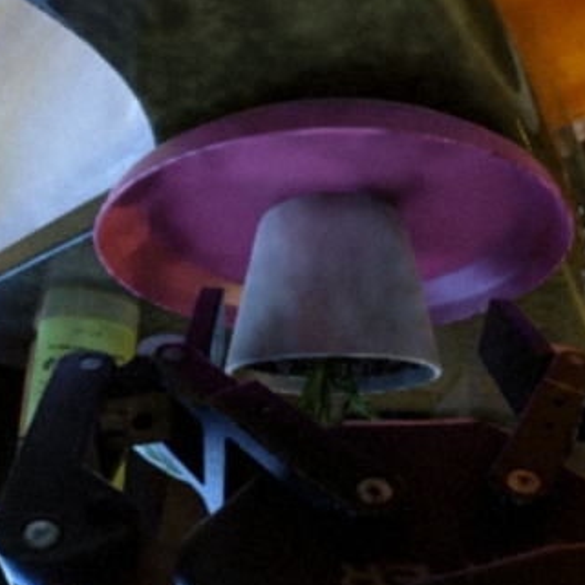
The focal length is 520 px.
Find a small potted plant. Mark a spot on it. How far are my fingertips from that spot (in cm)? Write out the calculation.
Where the fingertips would meet: at (352, 305), depth: about 17.3 cm
Small potted plant: at (309, 249), depth: about 17.2 cm
Ahead = object depth - fingertip depth = 17.2 - 17.3 = -0.1 cm
Right of the fingertips: about -1.5 cm
Down from the fingertips: about -1.9 cm
Total distance = sqrt(ahead^2 + right^2 + down^2) = sqrt((-0.1)^2 + (-1.5)^2 + (-1.9)^2) = 2.4 cm
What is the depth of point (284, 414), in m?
0.089
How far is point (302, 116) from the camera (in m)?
0.123
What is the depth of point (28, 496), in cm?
6.9
